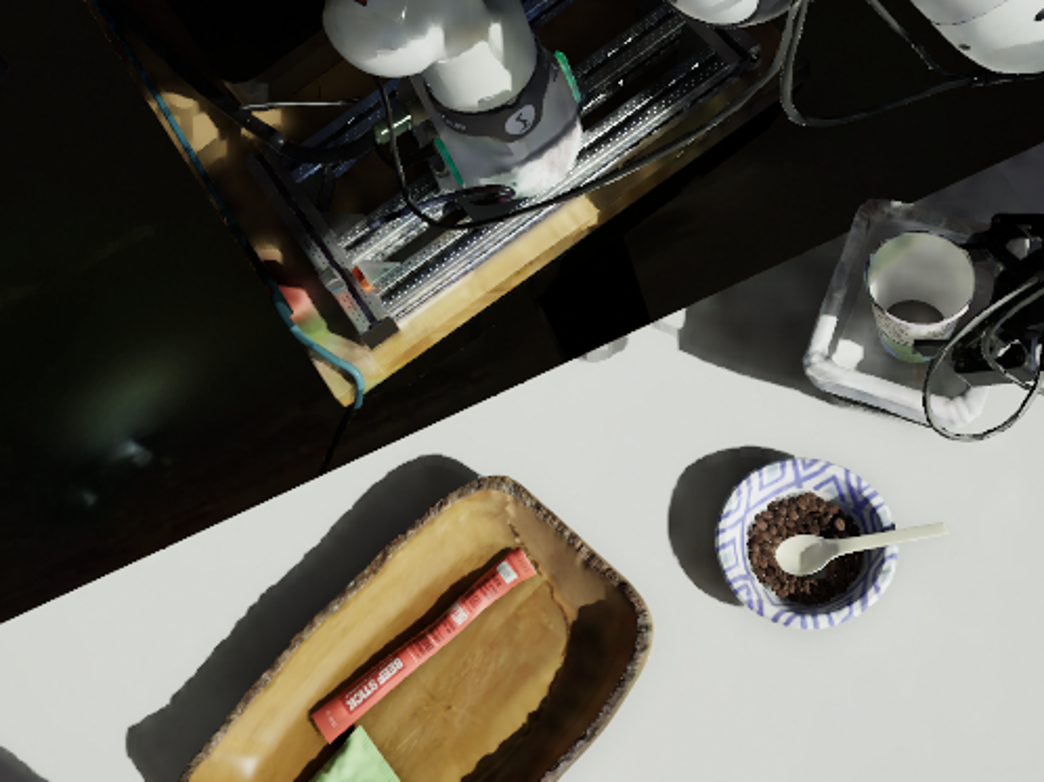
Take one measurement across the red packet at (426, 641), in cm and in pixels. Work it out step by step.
True size: about 24.7 cm
Edges: (321, 729), (527, 558)
Size in pixels = sqrt((527 - 321)^2 + (729 - 558)^2) = 268 px
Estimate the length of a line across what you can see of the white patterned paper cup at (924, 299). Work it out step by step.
True size: about 8.8 cm
Edges: (866, 262), (957, 320)
Size in pixels = sqrt((957 - 866)^2 + (320 - 262)^2) = 108 px
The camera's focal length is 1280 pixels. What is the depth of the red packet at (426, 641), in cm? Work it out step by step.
Distance from the camera = focal length * true size / size in pixels = 1280 * 24.7 / 268 = 118.0 cm
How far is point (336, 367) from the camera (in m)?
1.361
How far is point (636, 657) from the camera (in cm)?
109.5
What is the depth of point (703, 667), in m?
1.137
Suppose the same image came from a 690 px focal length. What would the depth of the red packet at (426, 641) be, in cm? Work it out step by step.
Distance from the camera = focal length * true size / size in pixels = 690 * 24.7 / 268 = 63.6 cm
